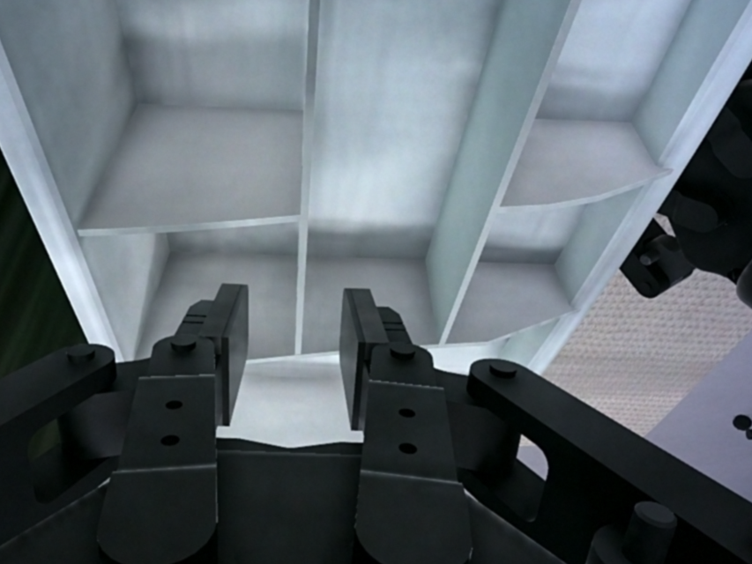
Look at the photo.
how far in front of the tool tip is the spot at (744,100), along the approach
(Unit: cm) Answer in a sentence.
The spot at (744,100) is 7.4 centimetres ahead.
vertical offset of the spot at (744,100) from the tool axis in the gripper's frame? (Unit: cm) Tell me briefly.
Approximately 5.4 centimetres up.
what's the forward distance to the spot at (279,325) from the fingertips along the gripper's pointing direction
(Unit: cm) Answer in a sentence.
The spot at (279,325) is 3.0 centimetres ahead.
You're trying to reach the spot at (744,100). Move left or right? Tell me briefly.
Right for the spot at (744,100).
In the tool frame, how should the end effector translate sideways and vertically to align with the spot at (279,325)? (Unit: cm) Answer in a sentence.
You'd move 0.5 centimetres to the left and 1.2 centimetres down.
